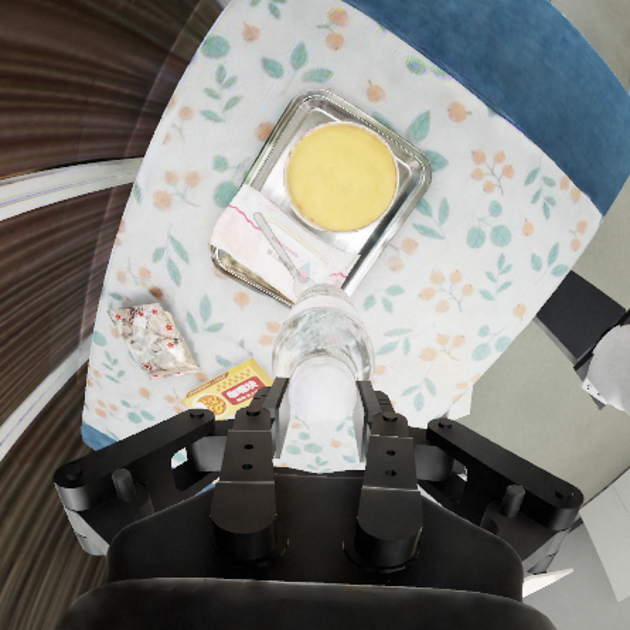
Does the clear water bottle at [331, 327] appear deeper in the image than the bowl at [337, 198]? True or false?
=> false
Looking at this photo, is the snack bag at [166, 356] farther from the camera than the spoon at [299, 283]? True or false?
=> true
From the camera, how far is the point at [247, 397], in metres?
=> roughly 0.502 m
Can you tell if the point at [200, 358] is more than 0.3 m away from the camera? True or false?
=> true
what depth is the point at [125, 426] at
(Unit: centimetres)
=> roughly 59.5 cm
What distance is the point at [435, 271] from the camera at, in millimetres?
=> roughly 417 mm
